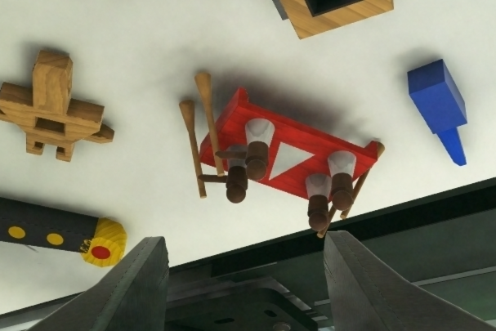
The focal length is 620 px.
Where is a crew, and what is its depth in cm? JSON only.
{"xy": [231, 147], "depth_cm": 25.5}
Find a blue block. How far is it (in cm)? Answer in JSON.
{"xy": [442, 95], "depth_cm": 23.6}
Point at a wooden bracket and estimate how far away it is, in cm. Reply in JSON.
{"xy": [47, 122], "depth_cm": 28.1}
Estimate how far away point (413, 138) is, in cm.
27.7
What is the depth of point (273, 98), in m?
0.263
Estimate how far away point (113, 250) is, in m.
0.353
